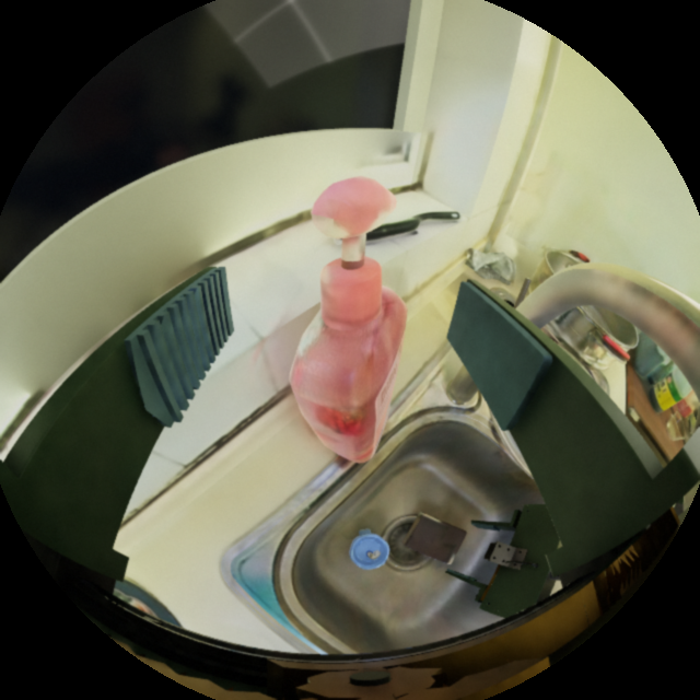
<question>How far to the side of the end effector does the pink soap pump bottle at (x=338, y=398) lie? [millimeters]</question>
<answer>3 mm to the left</answer>
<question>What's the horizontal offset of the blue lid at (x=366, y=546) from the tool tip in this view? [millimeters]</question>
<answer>31 mm to the right</answer>
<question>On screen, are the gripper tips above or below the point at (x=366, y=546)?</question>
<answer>above</answer>
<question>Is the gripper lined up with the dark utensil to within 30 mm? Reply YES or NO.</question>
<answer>NO</answer>
